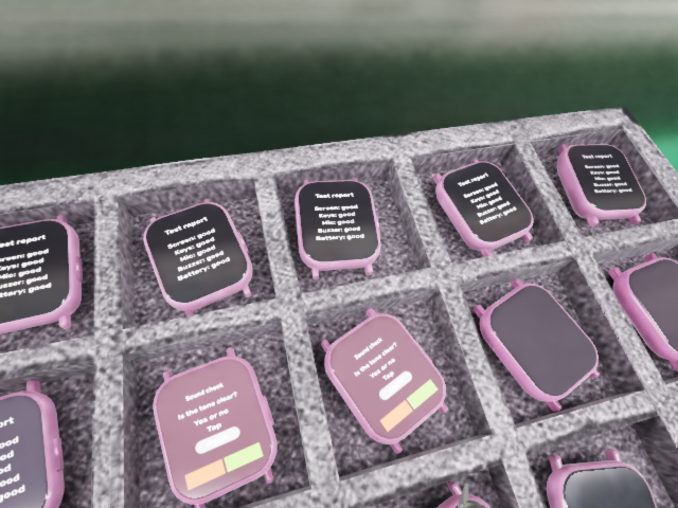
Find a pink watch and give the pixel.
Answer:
[215, 396]

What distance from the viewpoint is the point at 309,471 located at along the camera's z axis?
13.6 centimetres

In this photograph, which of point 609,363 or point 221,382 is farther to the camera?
point 609,363

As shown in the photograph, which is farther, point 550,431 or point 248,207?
point 248,207

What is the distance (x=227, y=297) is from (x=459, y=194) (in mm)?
121

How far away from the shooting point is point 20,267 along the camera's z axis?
6.09 inches

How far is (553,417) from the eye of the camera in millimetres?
151

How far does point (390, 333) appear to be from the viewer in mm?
161

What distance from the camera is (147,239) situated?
0.543 ft

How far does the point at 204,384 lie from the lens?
0.476ft

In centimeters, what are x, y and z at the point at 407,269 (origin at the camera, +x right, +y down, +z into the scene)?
(3.3, 0.7, 18.9)

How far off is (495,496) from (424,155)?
0.506ft

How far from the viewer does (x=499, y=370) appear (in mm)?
172

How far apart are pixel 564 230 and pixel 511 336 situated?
0.065 m

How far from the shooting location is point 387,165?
0.659 feet

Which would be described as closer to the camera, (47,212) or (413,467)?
(413,467)

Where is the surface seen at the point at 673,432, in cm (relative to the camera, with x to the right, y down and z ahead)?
(13.0, 6.9, 15.2)

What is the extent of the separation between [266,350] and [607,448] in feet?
0.484
